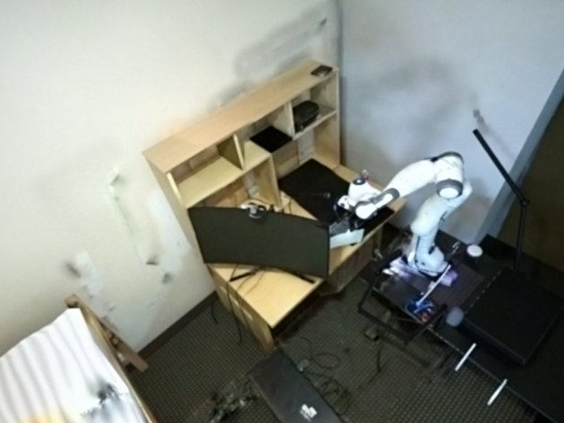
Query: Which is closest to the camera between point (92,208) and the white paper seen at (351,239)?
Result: Point (92,208).
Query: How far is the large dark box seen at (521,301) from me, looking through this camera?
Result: 170 centimeters.
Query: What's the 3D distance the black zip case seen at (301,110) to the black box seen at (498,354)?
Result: 163 centimeters.
